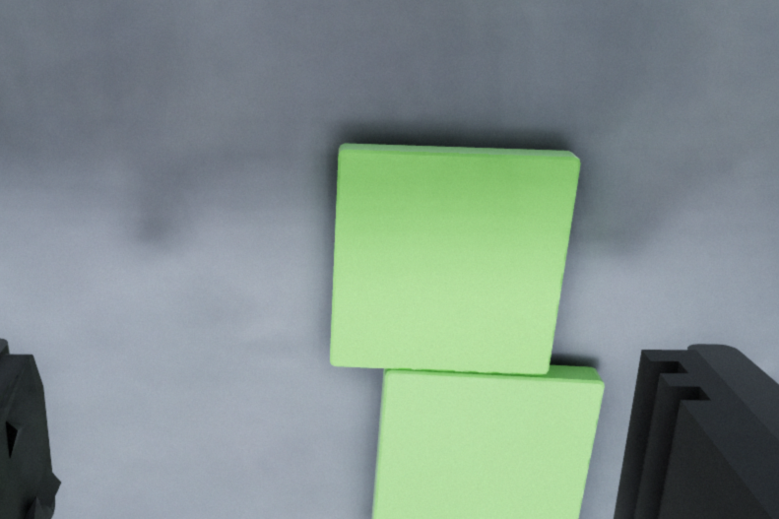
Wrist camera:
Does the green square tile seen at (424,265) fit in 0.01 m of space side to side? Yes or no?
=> No.
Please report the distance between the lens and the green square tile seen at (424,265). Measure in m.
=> About 0.100 m.
